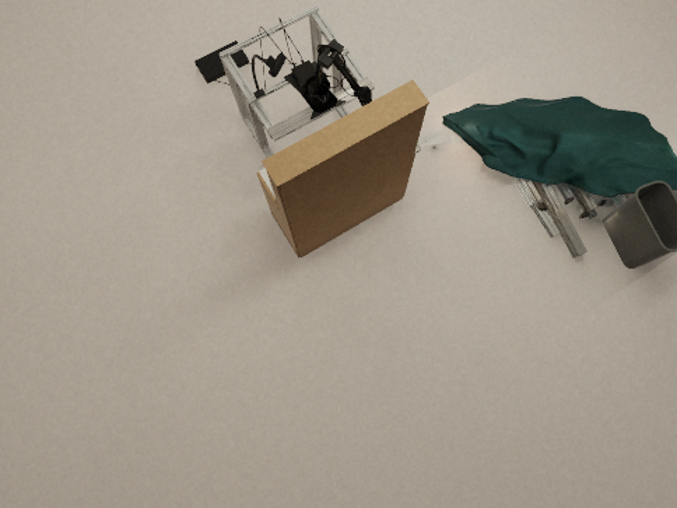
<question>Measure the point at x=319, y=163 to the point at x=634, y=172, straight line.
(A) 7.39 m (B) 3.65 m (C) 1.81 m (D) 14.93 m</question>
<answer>C</answer>
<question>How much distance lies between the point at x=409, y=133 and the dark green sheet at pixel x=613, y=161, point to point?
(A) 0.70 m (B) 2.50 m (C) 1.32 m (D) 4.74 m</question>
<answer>C</answer>
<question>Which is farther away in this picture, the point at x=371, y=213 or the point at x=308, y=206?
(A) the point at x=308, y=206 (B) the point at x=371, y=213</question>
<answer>B</answer>
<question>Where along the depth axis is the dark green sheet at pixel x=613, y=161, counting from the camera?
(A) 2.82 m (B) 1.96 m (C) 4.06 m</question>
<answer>A</answer>
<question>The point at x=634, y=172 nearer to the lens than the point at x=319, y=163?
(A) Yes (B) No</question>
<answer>B</answer>
